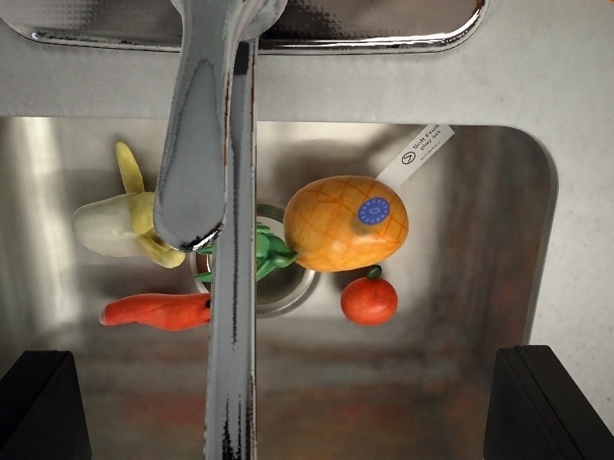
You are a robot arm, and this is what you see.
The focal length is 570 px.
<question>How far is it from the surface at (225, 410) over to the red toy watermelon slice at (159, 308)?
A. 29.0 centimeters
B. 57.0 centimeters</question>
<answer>A.</answer>
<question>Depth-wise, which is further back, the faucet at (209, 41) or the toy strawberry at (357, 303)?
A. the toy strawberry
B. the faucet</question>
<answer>A.</answer>
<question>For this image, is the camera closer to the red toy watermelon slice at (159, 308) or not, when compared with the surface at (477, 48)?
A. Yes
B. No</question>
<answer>B.</answer>
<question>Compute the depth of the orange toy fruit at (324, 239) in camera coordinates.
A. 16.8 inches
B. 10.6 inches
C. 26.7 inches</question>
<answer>A.</answer>
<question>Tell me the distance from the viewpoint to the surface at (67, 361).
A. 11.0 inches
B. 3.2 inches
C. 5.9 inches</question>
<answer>B.</answer>
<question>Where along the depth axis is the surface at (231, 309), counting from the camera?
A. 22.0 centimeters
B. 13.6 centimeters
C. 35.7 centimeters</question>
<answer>A.</answer>
